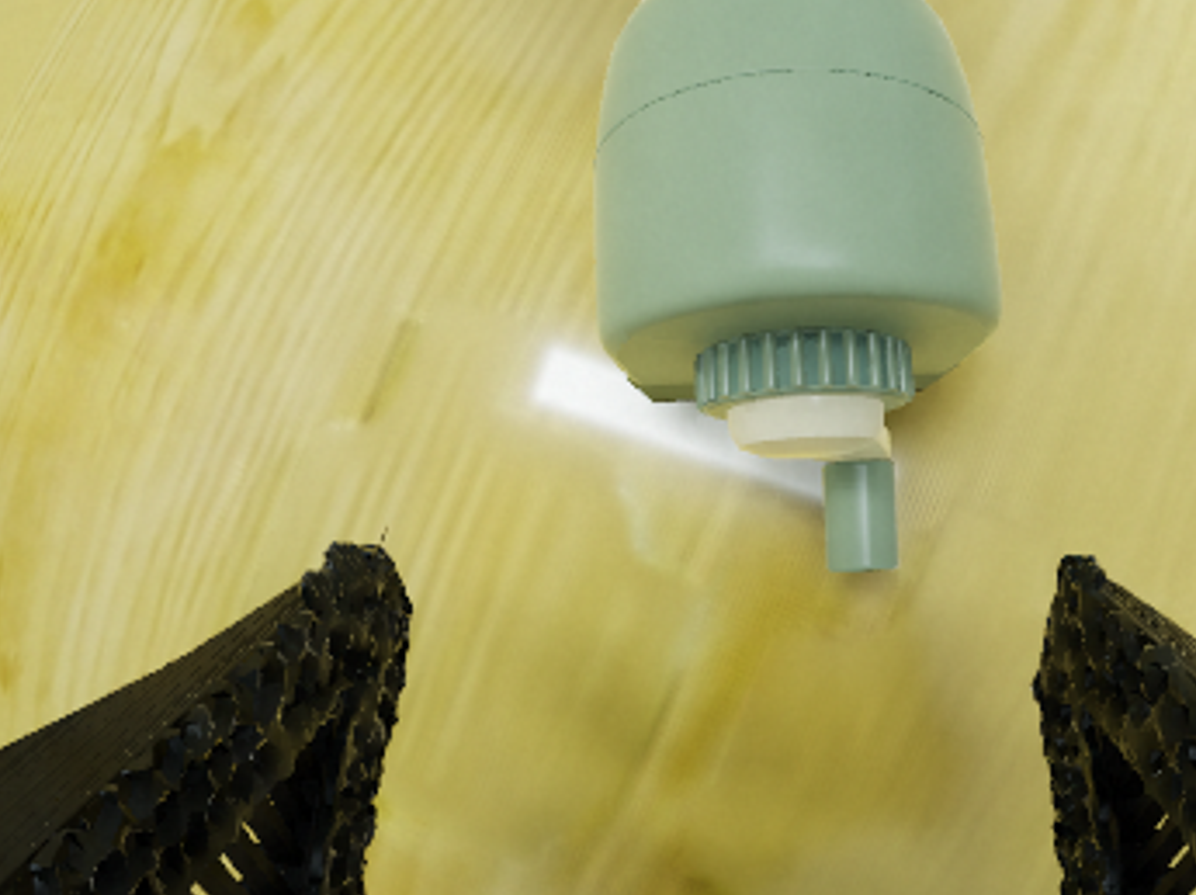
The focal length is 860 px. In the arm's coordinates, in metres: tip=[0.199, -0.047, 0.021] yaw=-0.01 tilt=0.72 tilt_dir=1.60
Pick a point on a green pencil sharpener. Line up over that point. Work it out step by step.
Green pencil sharpener: at (785, 102)
Where the gripper would land: (733, 575)
Gap right in the picture ≈ 0.006 m
Gap up in the picture ≈ 0.062 m
Picture right, in the arm's axes = (cos(yaw), sin(yaw)) = (cos(-0.01), sin(-0.01)) = (1.000, -0.010)
Picture up, in the arm's axes = (-sin(yaw), cos(yaw)) = (0.010, 1.000)
Move = gap right × picture right + gap up × picture up = 0.006 × (1.000, -0.010) + 0.062 × (0.010, 1.000) = (0.007, 0.062) m
Target = tip + move = (0.199, -0.047) + (0.007, 0.062) = (0.206, 0.015) m
Distance to move = √(0.007² + 0.062²) = 0.062 m
Lined up before moving (within 0.02 m)? 0.062 ≥ 0.02, so no
